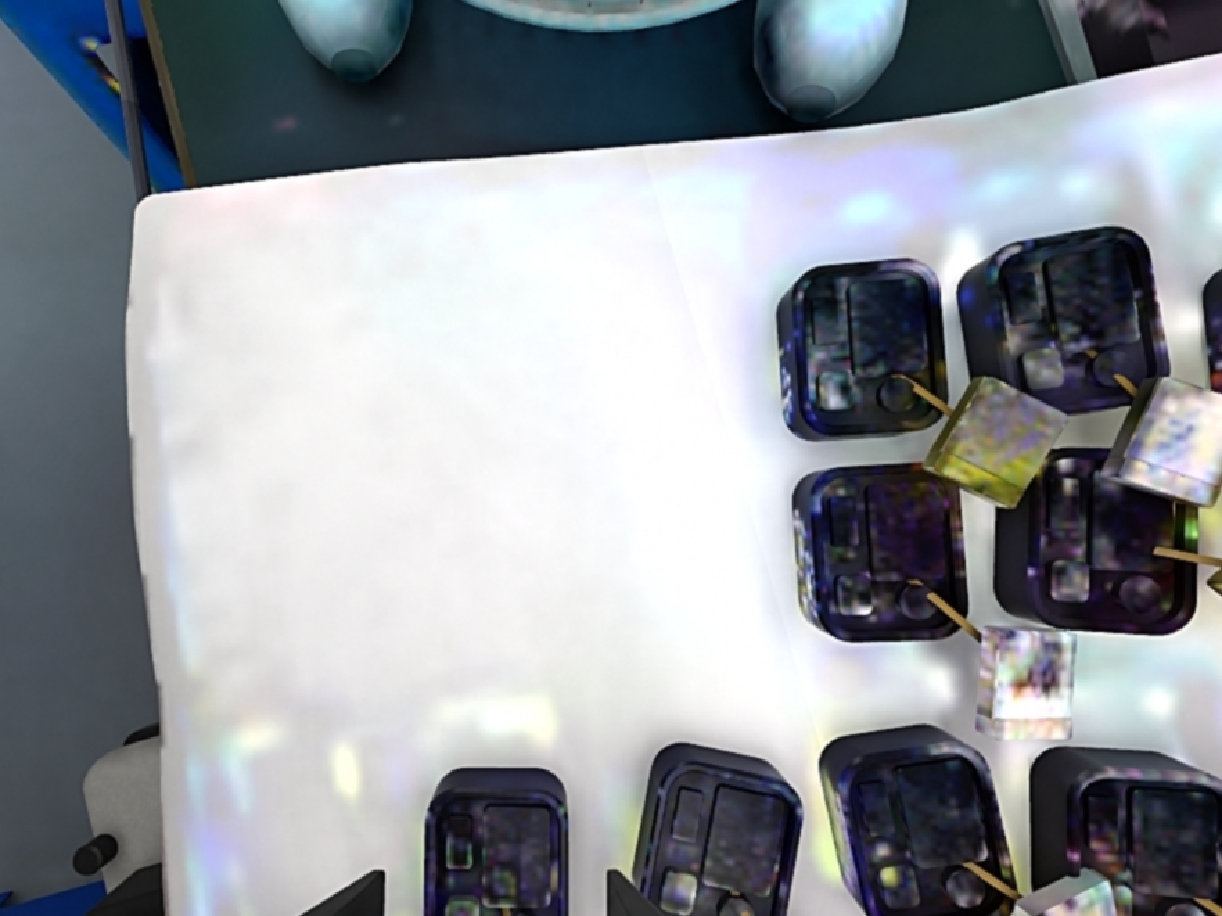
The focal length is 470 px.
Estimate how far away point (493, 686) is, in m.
0.145
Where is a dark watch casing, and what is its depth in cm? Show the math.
Position in the image: (468, 887)
Endpoints: (424, 912), (569, 893)
Span in pixels = √((569 - 424)² + (912 - 893)²) = 146 px
Real span ≈ 4.0 cm
Depth = focal length · real span / span in pixels = 470 · 4.0 / 146 = 12.9 cm
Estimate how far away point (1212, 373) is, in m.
0.132
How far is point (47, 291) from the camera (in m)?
0.919
